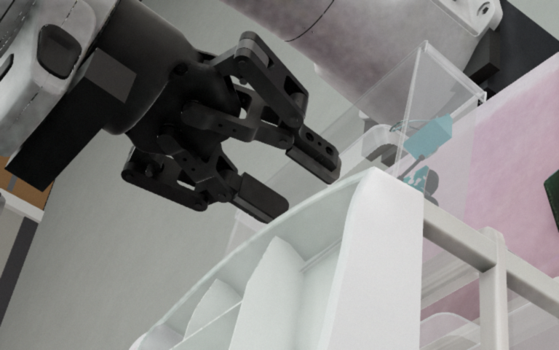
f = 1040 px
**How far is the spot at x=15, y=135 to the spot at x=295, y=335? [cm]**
18.3 centimeters.

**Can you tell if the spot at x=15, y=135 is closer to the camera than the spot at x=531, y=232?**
Yes.

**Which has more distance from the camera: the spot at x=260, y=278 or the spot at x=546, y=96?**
The spot at x=546, y=96.

